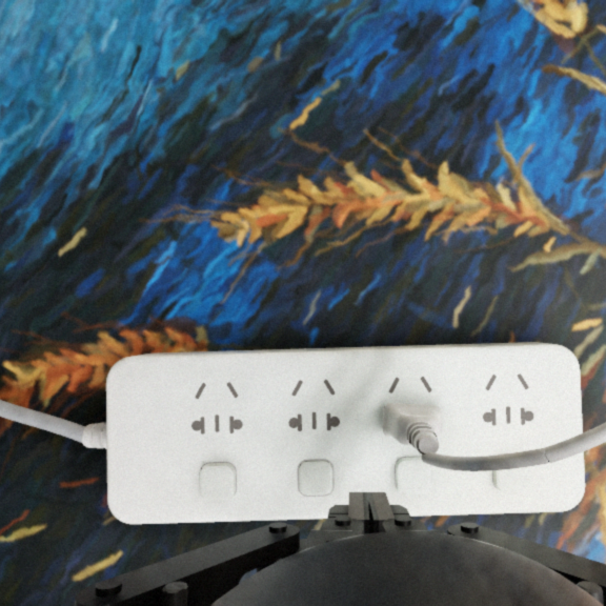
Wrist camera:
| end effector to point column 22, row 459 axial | 6.3 centimetres. |
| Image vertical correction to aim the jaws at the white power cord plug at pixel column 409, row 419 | Up. |
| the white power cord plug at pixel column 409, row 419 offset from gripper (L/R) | 1.6 centimetres right. |
